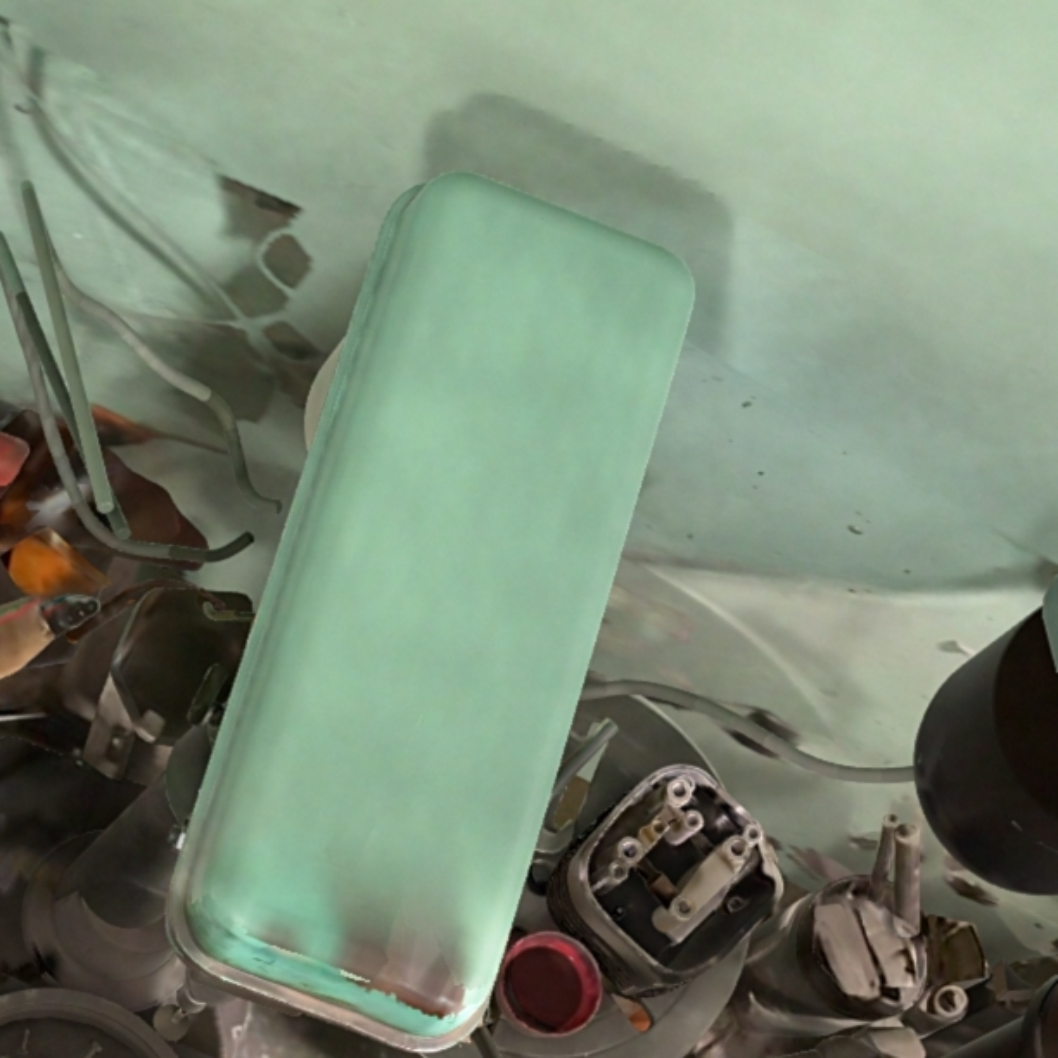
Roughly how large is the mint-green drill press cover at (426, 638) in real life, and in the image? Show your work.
True size ≈ 46.1 cm
Edge pixels: (307, 1012), (565, 207)
Apparent size = √((565 − 307)² + (1012 − 207)²) = 845 px
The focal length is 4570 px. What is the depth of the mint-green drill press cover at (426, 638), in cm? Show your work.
Depth = focal length × true size / apparent size = 4570 × 46.1 / 845 = 249.3 cm
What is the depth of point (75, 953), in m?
3.218
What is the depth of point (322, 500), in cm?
240.9
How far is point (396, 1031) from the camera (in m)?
2.371
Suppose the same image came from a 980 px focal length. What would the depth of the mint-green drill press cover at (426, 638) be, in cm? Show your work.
Depth = focal length × true size / apparent size = 980 × 46.1 / 845 = 53.5 cm
